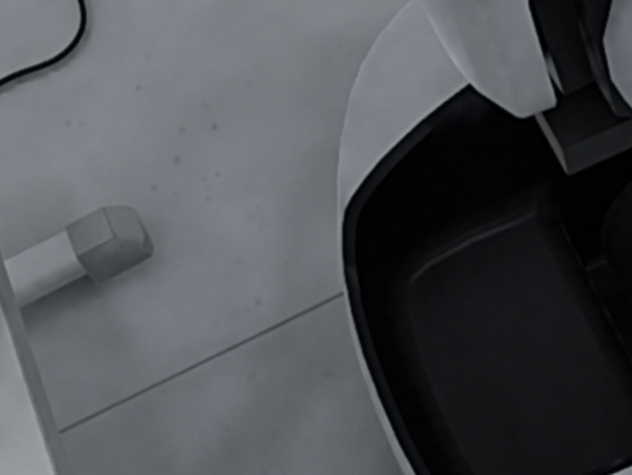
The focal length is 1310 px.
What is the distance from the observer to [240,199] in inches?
52.77

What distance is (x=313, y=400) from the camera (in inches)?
47.07

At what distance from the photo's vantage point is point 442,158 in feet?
3.008

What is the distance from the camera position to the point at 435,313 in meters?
0.948

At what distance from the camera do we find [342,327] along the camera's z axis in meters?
1.227

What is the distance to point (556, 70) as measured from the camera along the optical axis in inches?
21.84

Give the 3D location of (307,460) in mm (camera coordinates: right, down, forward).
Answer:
(-7, 198, 1166)

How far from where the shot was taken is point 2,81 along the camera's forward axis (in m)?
1.511

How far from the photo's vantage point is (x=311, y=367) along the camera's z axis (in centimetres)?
121.4

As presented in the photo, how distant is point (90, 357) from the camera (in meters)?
1.293

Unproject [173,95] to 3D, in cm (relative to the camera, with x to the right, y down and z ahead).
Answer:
(-15.0, -15.0, 144.0)
